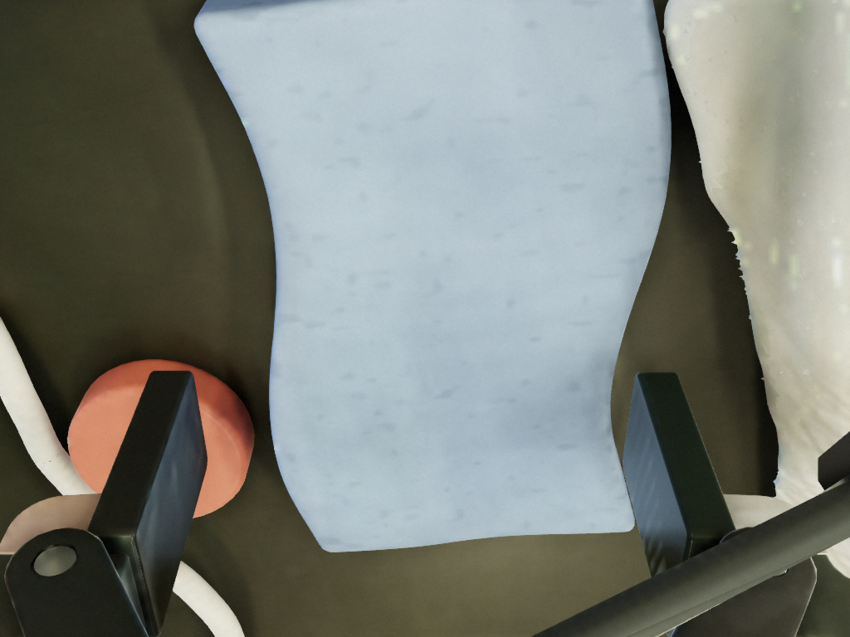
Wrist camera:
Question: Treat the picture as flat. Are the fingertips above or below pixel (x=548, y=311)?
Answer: The fingertips appear below pixel (x=548, y=311) in the picture.

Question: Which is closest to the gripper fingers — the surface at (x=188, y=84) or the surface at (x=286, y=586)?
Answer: Looks like the surface at (x=188, y=84).

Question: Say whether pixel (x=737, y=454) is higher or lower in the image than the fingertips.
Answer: In the image, pixel (x=737, y=454) appears lower than the fingertips.

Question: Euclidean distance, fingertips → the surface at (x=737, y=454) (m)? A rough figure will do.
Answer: It's 0.08 metres.

